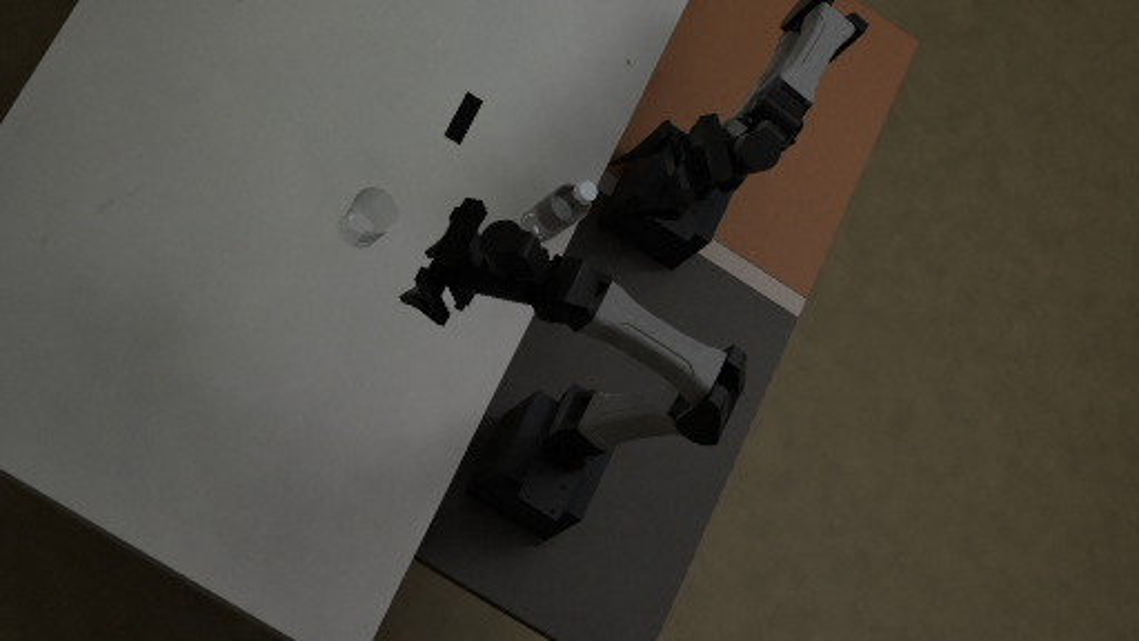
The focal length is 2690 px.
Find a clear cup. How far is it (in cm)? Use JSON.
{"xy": [370, 225], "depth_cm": 381.8}
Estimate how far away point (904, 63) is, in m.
4.474
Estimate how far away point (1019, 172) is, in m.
5.276
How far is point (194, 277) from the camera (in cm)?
369.7
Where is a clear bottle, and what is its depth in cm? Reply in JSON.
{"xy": [563, 205], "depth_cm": 380.7}
